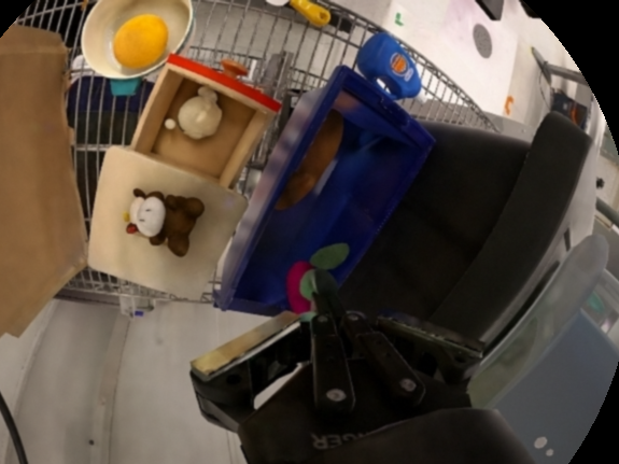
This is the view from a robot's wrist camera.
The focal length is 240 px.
To reach the yellow ball, the hand has to go left.
The arm brings its fingertips to the blue detergent bottle at x=394, y=65 by translating the gripper 11.5 centimeters right, 25.5 centimeters up and 11.9 centimeters forward.
The horizontal offset in the image from the tool tip to the yellow handled toy knife at x=312, y=11 is 1.0 centimeters right.
Measured in the wrist cam image, the yellow ball's vertical distance from the end effector's aim line is 24.8 centimeters up.
